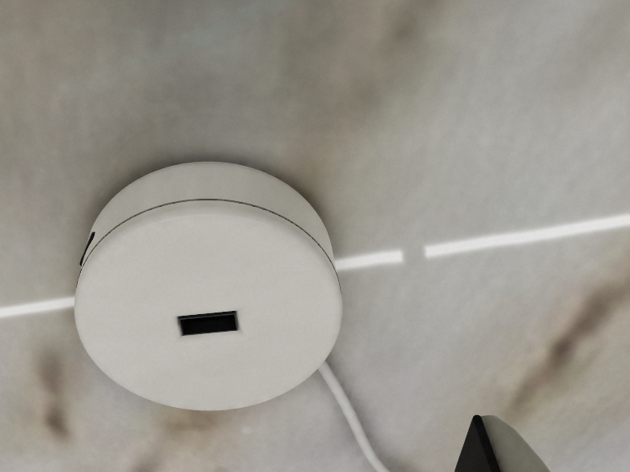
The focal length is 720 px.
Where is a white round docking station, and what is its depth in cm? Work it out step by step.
Position in the image: (165, 280)
Endpoints: (76, 286), (339, 286)
Size in pixels = 339 − 76 = 263 px
True size ≈ 5.6 cm
Distance = focal length × true size ÷ size in pixels = 720 × 5.6 ÷ 263 = 15.3 cm
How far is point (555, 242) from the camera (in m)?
0.175
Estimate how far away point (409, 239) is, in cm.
17.4
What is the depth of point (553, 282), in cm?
18.3
